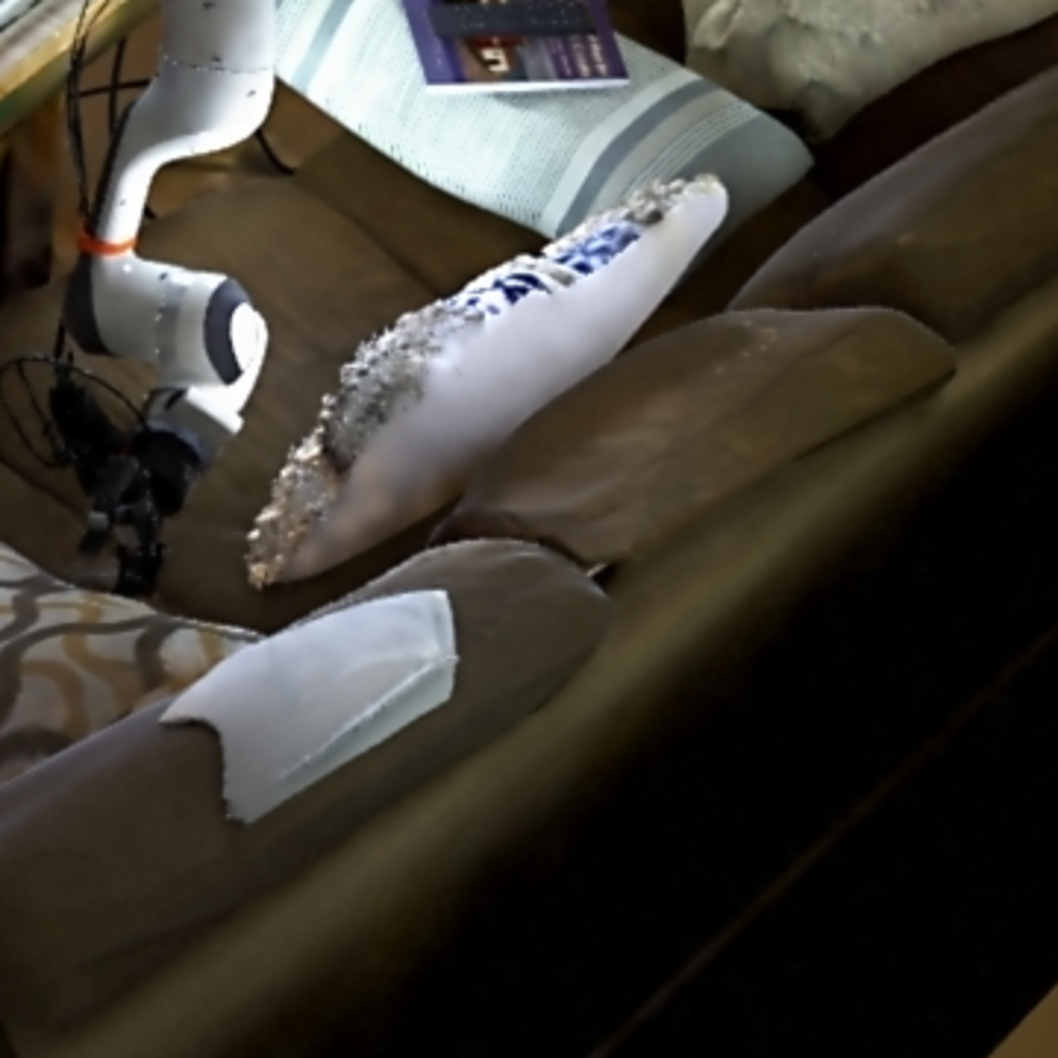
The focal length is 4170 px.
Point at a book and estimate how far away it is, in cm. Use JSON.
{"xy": [512, 63], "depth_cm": 458.4}
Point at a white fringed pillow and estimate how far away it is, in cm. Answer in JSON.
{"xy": [445, 418], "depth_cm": 393.3}
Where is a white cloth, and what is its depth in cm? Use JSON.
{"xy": [333, 697], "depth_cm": 349.1}
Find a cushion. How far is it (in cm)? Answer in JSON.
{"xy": [583, 477], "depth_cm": 387.9}
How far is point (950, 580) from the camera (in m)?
4.387
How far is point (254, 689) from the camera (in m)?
3.482
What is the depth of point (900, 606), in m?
4.302
